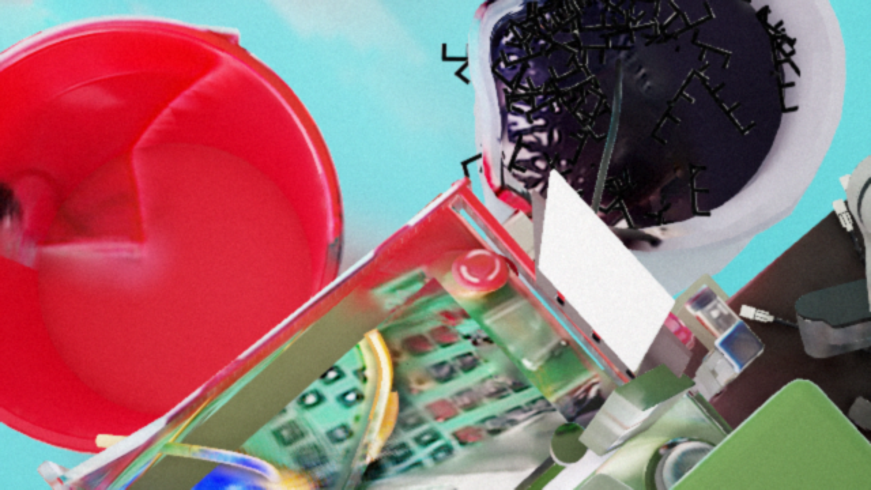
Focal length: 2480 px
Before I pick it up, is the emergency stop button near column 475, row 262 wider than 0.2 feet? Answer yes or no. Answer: No.
